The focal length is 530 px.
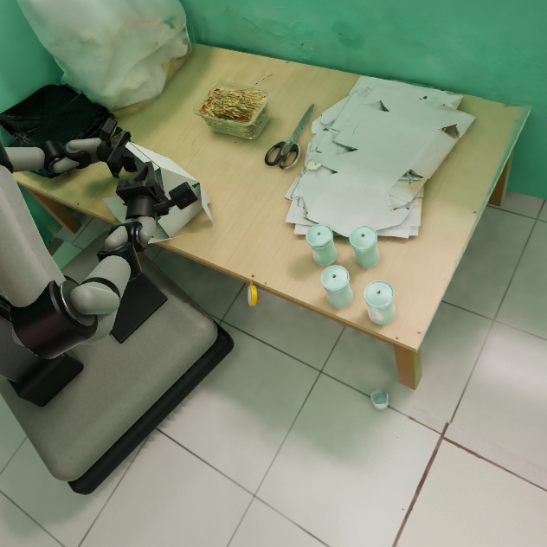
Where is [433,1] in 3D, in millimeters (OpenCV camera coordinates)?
(320, -547, 1056)

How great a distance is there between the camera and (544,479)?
1.072 m

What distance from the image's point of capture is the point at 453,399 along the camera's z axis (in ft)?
3.895

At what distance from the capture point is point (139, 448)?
1.308 metres

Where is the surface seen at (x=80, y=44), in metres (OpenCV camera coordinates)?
(-0.467, -0.552, 1.263)

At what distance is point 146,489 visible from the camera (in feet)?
4.118

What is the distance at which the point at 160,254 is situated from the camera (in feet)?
5.213

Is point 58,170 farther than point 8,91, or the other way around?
point 8,91

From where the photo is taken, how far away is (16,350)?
1.087 meters

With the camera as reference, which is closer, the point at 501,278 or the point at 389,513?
the point at 389,513

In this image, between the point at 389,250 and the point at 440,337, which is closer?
the point at 389,250

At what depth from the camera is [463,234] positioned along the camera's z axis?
1.036m

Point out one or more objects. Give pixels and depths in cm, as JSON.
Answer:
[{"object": "flat cardboard sheets", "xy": [399, 144], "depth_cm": 115.4}, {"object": "clear plastic tub", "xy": [260, 115], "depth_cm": 127.0}]

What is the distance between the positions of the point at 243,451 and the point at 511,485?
1.866 feet

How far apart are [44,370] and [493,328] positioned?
1.009m

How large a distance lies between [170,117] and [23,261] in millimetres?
901

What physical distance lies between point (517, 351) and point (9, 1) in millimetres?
1516

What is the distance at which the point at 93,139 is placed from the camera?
49.89 inches
